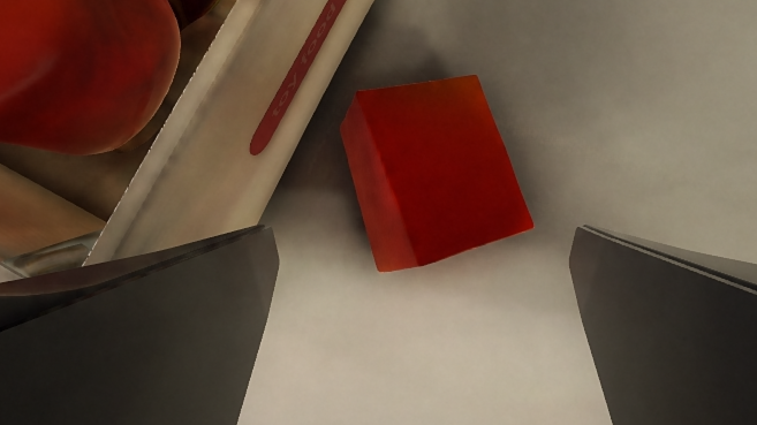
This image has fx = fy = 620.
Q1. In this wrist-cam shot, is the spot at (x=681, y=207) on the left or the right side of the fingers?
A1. right

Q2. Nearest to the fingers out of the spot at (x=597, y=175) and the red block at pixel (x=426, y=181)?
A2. the red block at pixel (x=426, y=181)

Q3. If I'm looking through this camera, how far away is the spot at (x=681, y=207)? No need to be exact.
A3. 0.17 metres

